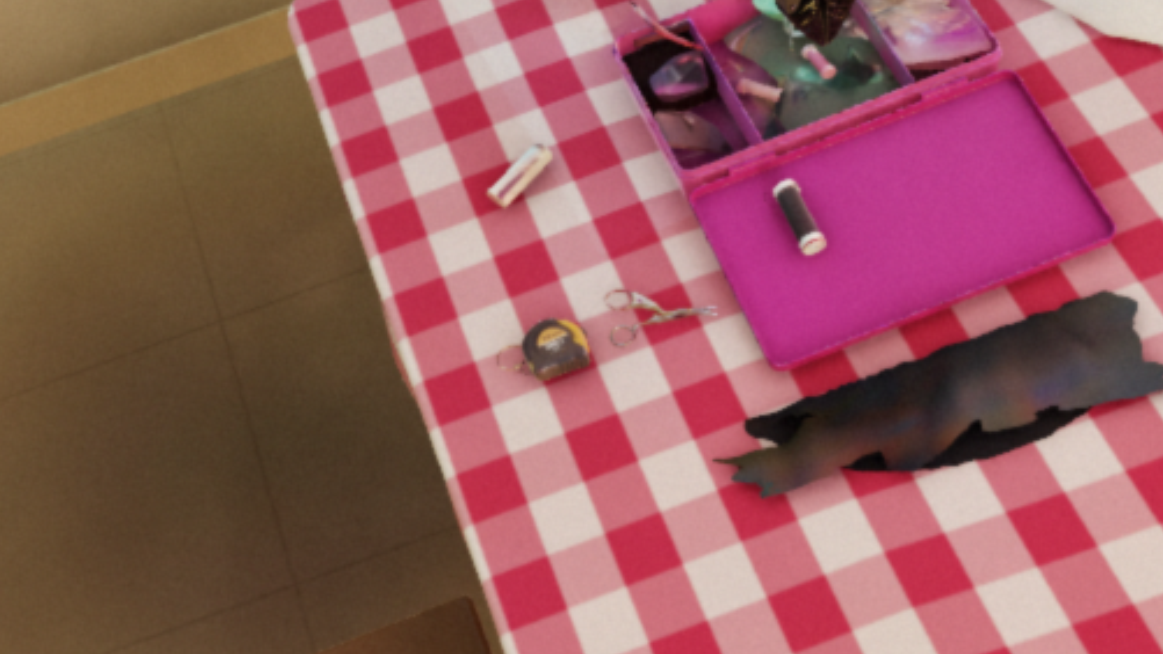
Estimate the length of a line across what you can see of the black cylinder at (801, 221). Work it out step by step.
Actual size ~ 6.2 cm
Endpoints: (782, 183), (817, 252)
Apparent size = sqrt((817 - 782)**2 + (252 - 183)**2) = 77 px
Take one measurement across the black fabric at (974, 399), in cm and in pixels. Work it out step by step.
Actual size ~ 30.3 cm
Endpoints: (749, 482), (1139, 339)
Apparent size = sqrt((1139 - 749)**2 + (482 - 339)**2) = 415 px
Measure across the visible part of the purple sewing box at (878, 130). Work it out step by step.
Actual size ~ 27.2 cm
Endpoints: (698, 222), (997, 70)
Apparent size = sqrt((997 - 698)**2 + (222 - 70)**2) = 335 px
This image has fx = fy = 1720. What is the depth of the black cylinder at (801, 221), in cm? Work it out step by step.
Depth = focal length * actual size / apparent size = 1720 * 6.2 / 77 = 138.5 cm
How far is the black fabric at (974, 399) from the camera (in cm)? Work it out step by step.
Depth = focal length * actual size / apparent size = 1720 * 30.3 / 415 = 125.6 cm
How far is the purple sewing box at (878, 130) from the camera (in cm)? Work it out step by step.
Depth = focal length * actual size / apparent size = 1720 * 27.2 / 335 = 139.7 cm
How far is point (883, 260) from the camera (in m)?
1.329
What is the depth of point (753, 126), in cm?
138.5
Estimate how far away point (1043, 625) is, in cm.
114.5
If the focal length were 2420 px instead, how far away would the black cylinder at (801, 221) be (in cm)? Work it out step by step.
Depth = focal length * actual size / apparent size = 2420 * 6.2 / 77 = 194.9 cm
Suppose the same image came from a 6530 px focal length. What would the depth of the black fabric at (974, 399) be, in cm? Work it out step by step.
Depth = focal length * actual size / apparent size = 6530 * 30.3 / 415 = 476.8 cm
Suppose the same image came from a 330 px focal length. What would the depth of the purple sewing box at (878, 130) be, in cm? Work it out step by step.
Depth = focal length * actual size / apparent size = 330 * 27.2 / 335 = 26.8 cm
